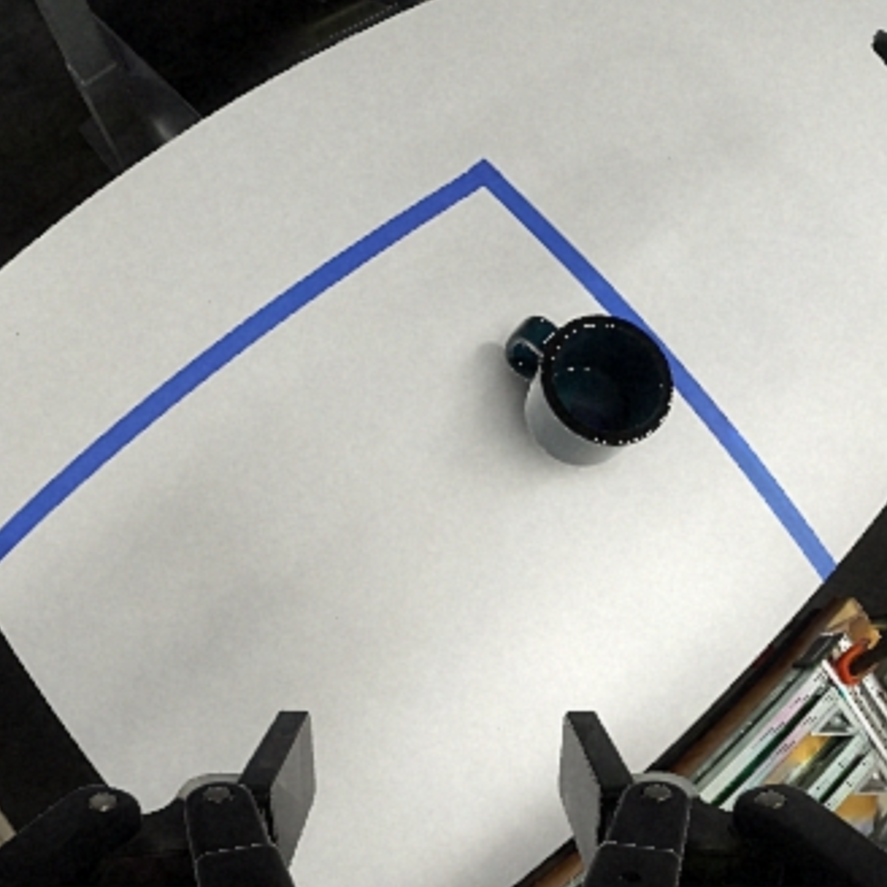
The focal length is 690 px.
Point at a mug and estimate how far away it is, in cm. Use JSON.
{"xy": [612, 371], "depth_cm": 56.5}
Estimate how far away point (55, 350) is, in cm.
56.8
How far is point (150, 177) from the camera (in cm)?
60.1
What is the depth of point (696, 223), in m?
0.624
